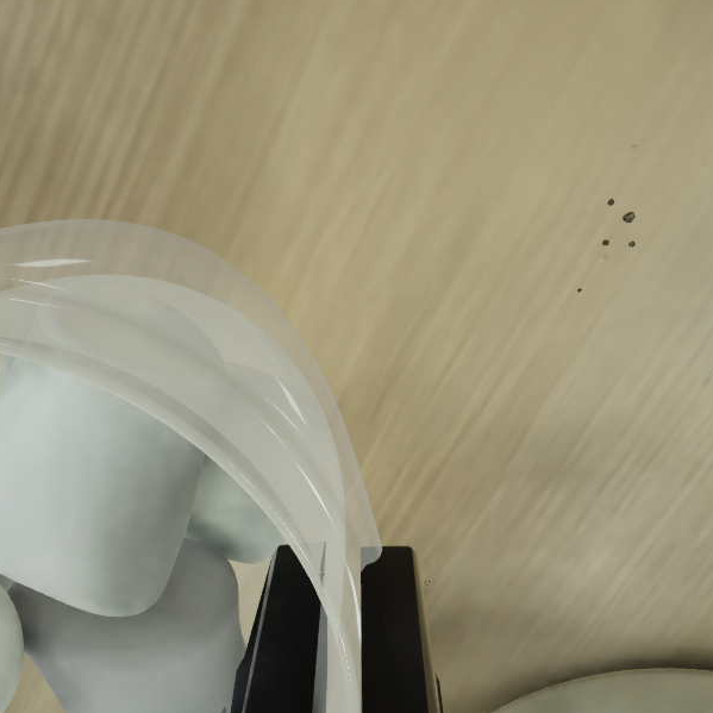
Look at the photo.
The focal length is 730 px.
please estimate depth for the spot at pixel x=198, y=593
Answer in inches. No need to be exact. approximately 4 in
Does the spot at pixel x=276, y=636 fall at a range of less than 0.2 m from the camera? yes
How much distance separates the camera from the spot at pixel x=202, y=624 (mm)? approximately 106 mm
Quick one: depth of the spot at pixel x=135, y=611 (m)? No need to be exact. approximately 0.09 m
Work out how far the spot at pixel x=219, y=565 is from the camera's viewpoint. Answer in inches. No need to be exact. approximately 5 in
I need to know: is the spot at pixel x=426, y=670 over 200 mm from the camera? no
